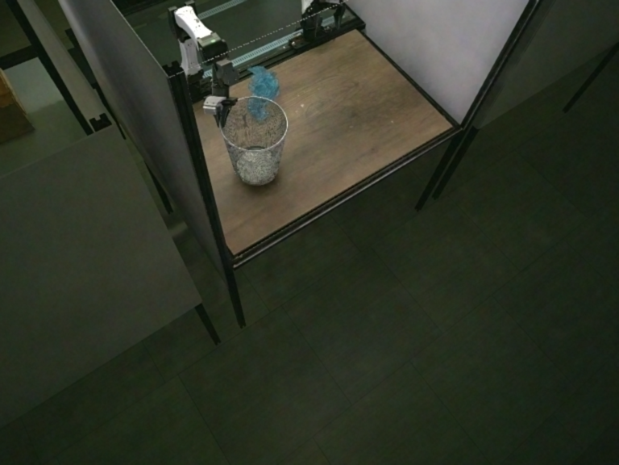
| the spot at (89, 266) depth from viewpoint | 1.07 m. |
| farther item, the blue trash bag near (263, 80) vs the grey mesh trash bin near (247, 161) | The blue trash bag. |
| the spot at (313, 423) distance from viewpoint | 2.14 m. |
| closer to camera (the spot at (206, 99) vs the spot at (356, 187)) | The spot at (206, 99). |
